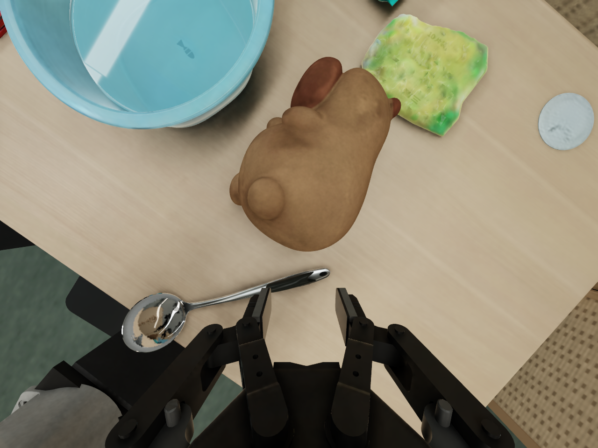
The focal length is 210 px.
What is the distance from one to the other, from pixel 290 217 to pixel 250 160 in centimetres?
6.6

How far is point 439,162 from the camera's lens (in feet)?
0.985

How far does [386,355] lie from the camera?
11.7 centimetres

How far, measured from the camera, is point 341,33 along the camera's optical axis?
286 millimetres

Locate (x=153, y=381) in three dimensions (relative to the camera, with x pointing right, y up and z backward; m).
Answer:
(-0.262, -0.284, -0.380)

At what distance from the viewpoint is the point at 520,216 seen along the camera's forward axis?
0.307m

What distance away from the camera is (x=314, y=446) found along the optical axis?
0.225 ft

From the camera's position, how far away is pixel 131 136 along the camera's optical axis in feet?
0.972

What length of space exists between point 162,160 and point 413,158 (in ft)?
1.167

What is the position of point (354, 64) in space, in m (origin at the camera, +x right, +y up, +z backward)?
(0.076, 0.218, -0.289)

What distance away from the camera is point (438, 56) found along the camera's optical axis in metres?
0.254

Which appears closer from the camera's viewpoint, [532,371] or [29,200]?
[29,200]

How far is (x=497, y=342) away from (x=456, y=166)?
10.86 inches

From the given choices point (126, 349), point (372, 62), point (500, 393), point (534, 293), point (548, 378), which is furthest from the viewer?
point (500, 393)

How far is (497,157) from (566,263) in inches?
7.58

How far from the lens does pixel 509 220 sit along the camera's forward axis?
1.008 feet
